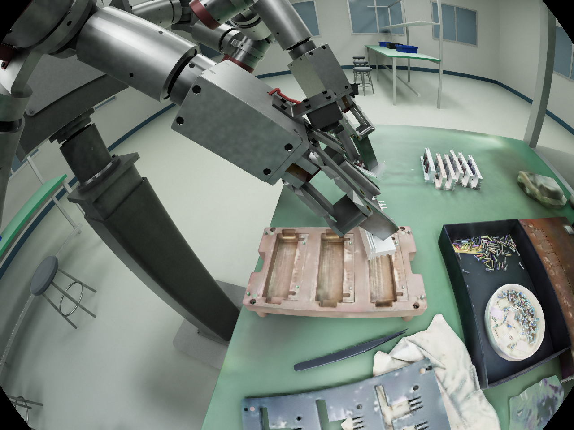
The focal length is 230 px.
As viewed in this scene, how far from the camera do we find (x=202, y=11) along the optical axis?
21.7cm

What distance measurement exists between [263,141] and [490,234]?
1.198 feet

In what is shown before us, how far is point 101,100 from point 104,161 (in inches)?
5.28

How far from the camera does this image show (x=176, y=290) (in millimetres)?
589

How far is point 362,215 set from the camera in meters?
0.157

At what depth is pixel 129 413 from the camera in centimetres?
63.6

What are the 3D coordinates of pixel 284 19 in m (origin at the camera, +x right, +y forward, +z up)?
(-0.003, 0.236, 0.269)

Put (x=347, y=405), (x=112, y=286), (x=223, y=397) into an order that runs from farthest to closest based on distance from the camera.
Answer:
(x=112, y=286), (x=223, y=397), (x=347, y=405)

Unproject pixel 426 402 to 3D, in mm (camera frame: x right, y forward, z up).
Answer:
(133, 139, -180)

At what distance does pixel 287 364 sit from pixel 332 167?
0.679 ft

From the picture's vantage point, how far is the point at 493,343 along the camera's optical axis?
157 millimetres

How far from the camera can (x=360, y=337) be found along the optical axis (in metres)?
0.221

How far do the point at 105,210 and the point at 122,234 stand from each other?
0.069 meters

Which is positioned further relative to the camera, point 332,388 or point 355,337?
point 355,337

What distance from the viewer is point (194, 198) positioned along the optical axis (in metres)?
1.855

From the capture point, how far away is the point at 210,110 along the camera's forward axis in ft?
0.391

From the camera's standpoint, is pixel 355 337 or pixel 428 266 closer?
pixel 355 337

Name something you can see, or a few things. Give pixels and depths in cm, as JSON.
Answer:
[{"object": "black tweezers", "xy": [354, 351], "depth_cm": 20.4}, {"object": "heat sink bar", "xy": [438, 181], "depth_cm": 37.4}, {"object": "black tray", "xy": [478, 280], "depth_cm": 22.4}, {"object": "rectangular plate", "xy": [372, 416], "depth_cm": 14.6}]
